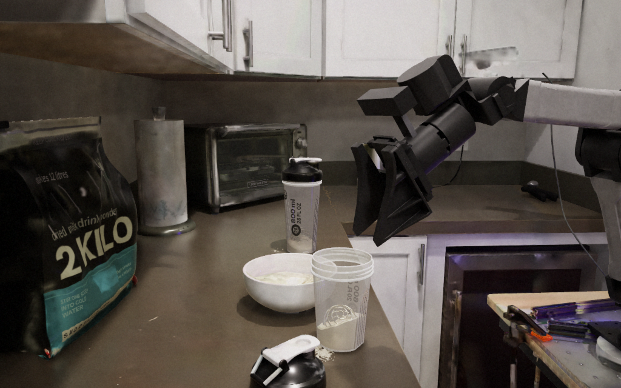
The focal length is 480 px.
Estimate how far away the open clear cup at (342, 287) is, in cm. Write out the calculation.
Physical span ≈ 15.5 cm
Endpoints: (342, 247), (342, 352)
Span in pixels = 352 - 247 = 105 px
Depth = focal length × physical span / span in pixels = 480 × 15.5 / 105 = 70.9 cm
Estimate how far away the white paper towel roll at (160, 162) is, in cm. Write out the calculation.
Physical span ≈ 28.1 cm
Endpoints: (158, 120), (163, 226)
Span in pixels = √((163 - 158)² + (226 - 120)²) = 106 px
Depth = focal length × physical span / span in pixels = 480 × 28.1 / 106 = 127.2 cm
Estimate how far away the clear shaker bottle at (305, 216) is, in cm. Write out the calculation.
Physical span ≈ 7.9 cm
Endpoints: (285, 217), (318, 216)
Span in pixels = √((318 - 285)² + (217 - 216)²) = 33 px
Depth = focal length × physical span / span in pixels = 480 × 7.9 / 33 = 114.9 cm
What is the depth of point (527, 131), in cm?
207.1
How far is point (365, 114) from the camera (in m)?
0.645
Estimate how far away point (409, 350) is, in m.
1.536
